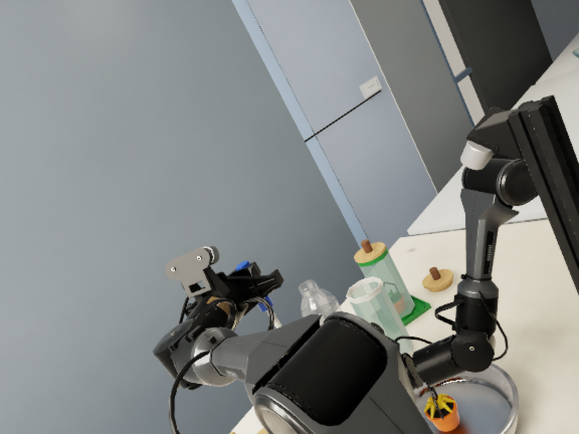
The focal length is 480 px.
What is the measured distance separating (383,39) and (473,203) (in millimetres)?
1650

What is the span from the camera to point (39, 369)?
1283mm

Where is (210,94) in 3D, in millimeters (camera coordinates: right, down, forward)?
(-270, -417, 1633)

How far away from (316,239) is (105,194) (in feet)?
2.613

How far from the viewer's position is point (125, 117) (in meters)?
1.462

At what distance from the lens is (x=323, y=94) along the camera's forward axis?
1919 mm

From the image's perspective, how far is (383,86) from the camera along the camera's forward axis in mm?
2119

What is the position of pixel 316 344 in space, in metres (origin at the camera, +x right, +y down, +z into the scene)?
(0.019, 0.092, 0.347)

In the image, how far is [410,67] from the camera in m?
2.230

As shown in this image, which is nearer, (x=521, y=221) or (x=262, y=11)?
(x=521, y=221)

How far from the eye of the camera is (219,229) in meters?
1.617

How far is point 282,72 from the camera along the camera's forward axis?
5.944 ft

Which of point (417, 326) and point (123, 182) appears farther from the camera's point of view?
point (123, 182)

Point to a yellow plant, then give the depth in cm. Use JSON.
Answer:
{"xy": [448, 419], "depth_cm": 81.5}

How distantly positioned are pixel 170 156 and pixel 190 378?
1141mm

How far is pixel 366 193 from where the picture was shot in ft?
6.610

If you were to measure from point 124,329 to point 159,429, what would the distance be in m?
0.331

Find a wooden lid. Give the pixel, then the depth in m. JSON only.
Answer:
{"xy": [364, 254], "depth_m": 1.180}

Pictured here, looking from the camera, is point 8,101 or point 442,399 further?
point 8,101
